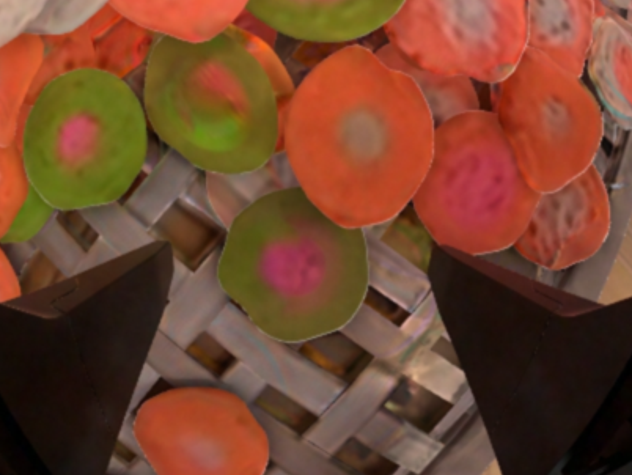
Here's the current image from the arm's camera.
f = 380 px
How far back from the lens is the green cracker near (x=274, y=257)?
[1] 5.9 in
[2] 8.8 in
[1] 5.9 in
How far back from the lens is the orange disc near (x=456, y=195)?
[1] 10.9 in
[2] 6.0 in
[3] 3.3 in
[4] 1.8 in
[2] 6.0 in
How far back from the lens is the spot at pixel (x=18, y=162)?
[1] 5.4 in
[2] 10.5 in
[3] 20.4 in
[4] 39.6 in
[1] 5.4 in
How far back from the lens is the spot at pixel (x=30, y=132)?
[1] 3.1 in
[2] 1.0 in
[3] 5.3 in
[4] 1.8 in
[3] 5.3 in
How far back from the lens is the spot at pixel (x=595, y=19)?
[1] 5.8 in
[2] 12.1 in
[1] 5.8 in
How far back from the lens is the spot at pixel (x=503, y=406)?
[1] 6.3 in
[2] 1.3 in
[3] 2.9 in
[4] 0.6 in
[3] 2.9 in
